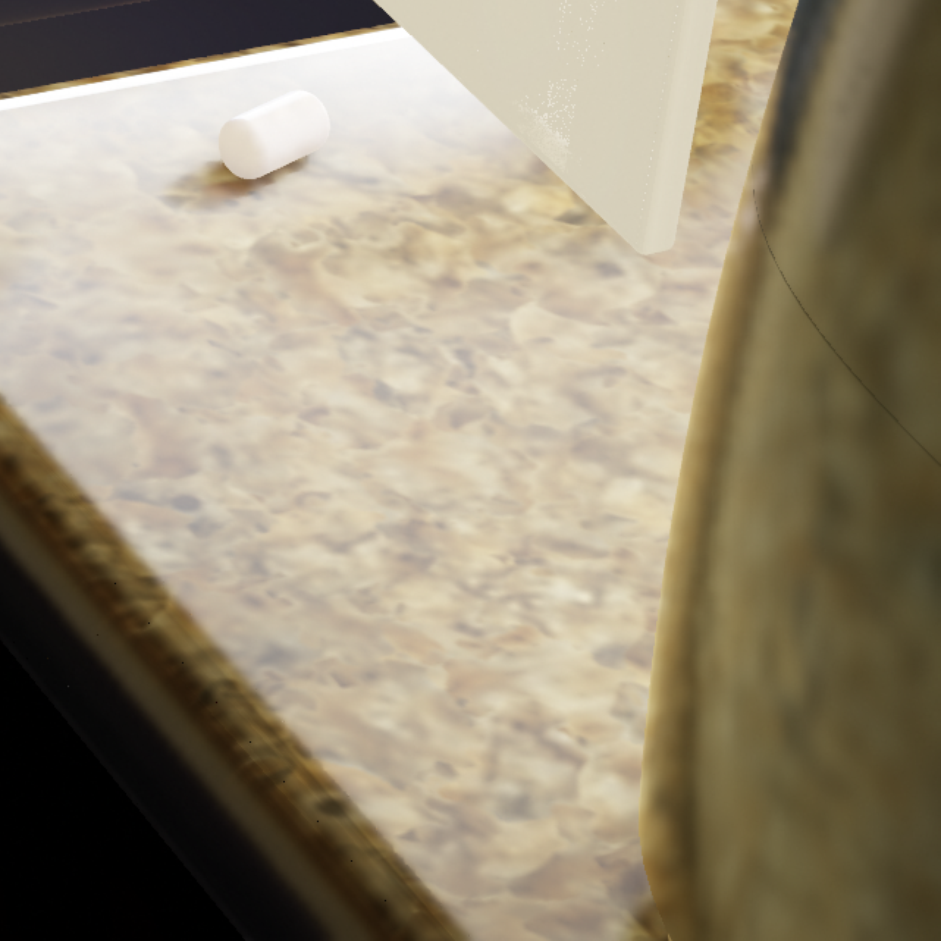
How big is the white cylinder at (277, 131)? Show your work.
Actual size ≈ 2.8 cm
Endpoints: (221, 158), (325, 110)
Size in the image = sqrt((325 - 221)^2 + (158 - 110)^2) = 115 px
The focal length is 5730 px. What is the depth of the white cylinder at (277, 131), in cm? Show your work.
Depth = focal length * actual size / size in the image = 5730 * 2.8 / 115 = 139.5 cm
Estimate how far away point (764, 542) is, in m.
1.042
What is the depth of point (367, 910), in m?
1.147
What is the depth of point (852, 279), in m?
1.005
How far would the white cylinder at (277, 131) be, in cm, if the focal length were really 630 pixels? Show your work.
Depth = focal length * actual size / size in the image = 630 * 2.8 / 115 = 15.3 cm
